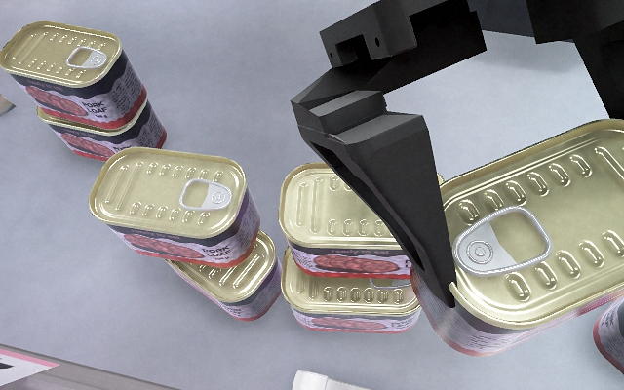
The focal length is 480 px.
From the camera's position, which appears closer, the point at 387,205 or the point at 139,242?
the point at 387,205

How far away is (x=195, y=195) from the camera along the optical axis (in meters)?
0.299

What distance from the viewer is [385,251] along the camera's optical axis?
0.898ft

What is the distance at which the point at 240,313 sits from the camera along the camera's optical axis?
1.147ft

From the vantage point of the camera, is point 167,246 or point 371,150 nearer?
point 371,150

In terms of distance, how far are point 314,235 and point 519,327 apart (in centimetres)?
14.5

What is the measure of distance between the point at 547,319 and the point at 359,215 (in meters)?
0.144

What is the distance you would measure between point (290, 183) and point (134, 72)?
18.8cm

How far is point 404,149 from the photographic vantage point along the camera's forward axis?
0.120m

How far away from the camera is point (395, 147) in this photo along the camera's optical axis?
0.119 m

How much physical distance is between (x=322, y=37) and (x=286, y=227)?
13.8 cm

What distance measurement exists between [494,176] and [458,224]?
0.025m

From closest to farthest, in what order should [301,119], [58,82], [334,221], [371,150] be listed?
[371,150]
[301,119]
[334,221]
[58,82]

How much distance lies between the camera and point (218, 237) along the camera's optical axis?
0.946 ft

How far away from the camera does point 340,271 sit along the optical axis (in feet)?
1.007

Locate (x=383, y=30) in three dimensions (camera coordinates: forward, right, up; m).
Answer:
(0.118, 0.018, 0.040)

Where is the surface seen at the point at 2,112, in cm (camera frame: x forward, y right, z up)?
(50.5, -32.7, 8.7)

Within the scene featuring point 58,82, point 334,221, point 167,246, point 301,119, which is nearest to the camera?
point 301,119

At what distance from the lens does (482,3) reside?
42.8 cm

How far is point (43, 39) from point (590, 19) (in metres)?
0.401

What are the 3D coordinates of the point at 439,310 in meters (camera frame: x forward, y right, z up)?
(0.183, 0.049, -0.044)

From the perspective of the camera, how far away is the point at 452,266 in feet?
0.496

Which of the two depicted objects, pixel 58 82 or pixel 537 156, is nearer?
pixel 537 156
